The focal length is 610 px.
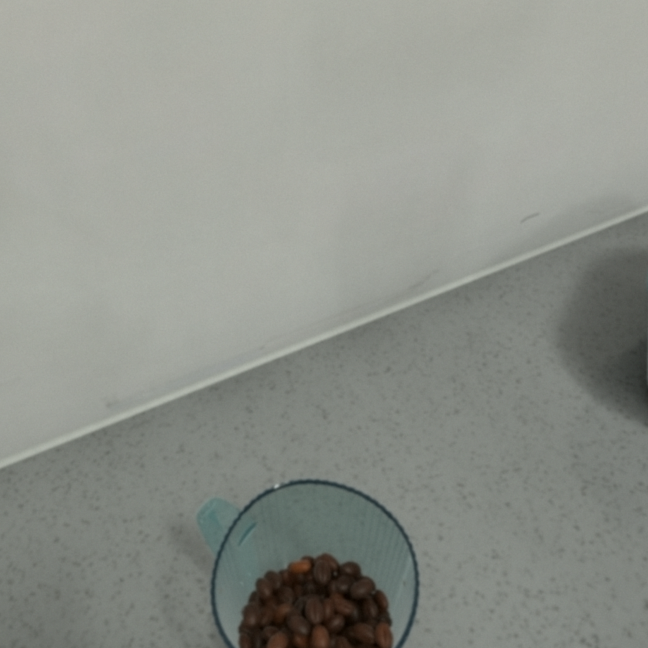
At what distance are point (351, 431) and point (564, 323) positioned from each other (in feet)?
0.68

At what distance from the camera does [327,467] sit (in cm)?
40.9

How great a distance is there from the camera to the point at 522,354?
0.48 metres

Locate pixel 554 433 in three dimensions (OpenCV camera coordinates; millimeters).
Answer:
(158, 76, 432)

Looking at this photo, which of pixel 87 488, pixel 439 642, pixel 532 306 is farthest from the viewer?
pixel 532 306

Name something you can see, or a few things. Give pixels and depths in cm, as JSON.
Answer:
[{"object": "clear blue cup", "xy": [282, 542], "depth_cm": 29.8}]

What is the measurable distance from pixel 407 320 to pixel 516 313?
0.297 feet

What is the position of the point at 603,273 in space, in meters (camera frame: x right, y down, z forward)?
(0.245, -0.044, 0.556)

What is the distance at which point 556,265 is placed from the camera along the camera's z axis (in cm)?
56.5

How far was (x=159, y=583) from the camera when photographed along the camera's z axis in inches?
13.82

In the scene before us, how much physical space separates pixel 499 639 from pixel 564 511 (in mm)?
94

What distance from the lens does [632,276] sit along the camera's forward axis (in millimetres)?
554

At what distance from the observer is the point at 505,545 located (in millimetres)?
374

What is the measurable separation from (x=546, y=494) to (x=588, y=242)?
285mm

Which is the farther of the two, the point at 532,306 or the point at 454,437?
the point at 532,306

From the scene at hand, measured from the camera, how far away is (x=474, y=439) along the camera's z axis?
0.43 meters

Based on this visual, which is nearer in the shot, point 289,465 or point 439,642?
point 439,642

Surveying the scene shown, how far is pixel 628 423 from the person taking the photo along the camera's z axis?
44.0cm
